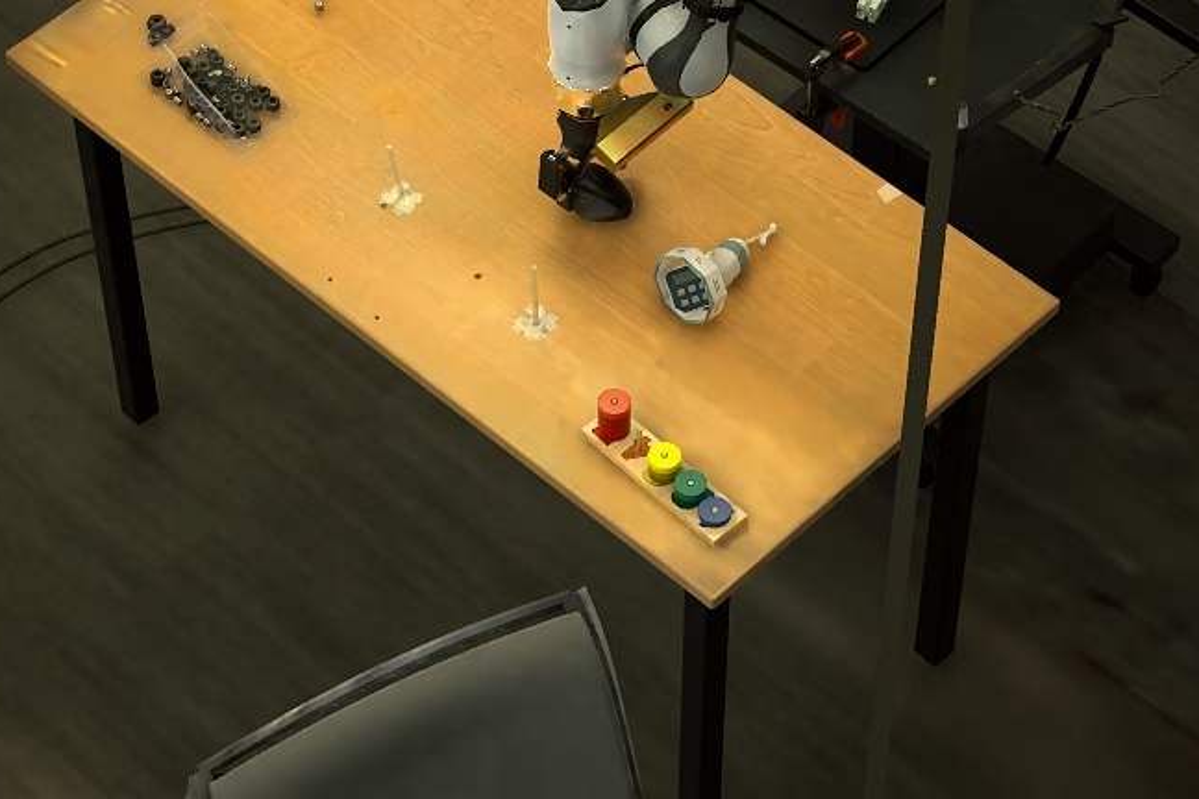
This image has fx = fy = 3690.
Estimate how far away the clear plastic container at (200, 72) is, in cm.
456.5
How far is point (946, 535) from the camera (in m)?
4.646
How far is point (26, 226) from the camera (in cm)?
537.6
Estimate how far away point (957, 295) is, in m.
4.327
